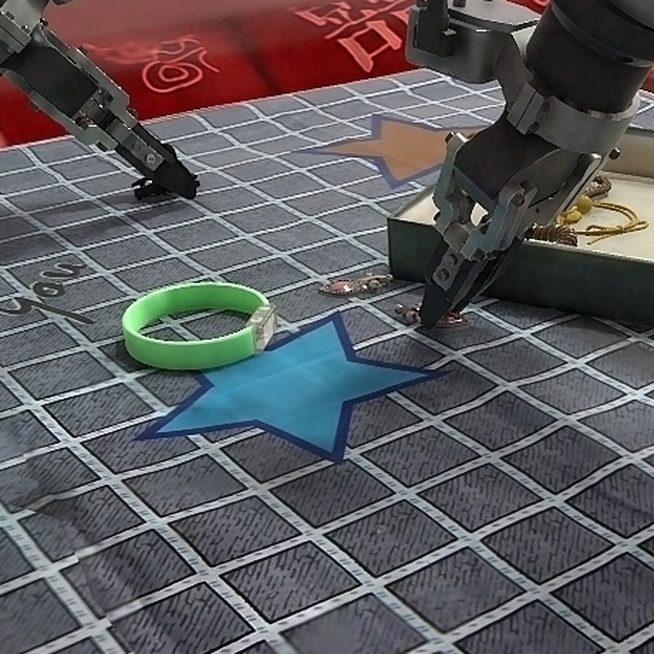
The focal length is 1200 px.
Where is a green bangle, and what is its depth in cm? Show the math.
Position in the image: (235, 296)
Edge pixels: (122, 326), (278, 326)
Size in pixels = 278 - 122 = 156 px
Actual size ≈ 7.2 cm
Depth = focal length · actual size / size in pixels = 1200 · 7.2 / 156 = 55.4 cm
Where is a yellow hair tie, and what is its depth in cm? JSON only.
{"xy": [569, 218], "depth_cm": 70.6}
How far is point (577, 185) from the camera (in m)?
0.544
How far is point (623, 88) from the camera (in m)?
0.476
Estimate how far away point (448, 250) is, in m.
0.548
